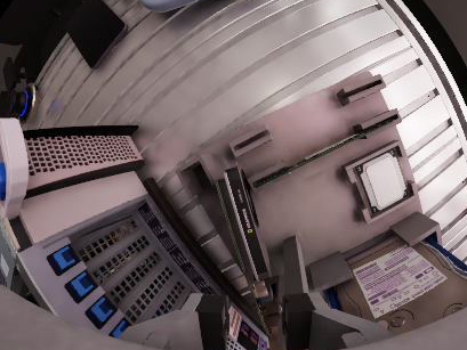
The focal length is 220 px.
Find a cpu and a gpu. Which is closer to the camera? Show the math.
Cpu: at (383, 194), depth ≈ 19.2 cm
Gpu: at (239, 189), depth ≈ 14.7 cm
Comparison: 14.7 < 19.2
Closer: gpu
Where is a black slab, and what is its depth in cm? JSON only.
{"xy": [97, 32], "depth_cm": 17.7}
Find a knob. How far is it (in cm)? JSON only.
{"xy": [31, 110], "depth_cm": 19.9}
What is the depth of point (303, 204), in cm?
21.3
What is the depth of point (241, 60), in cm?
19.1
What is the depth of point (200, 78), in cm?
19.7
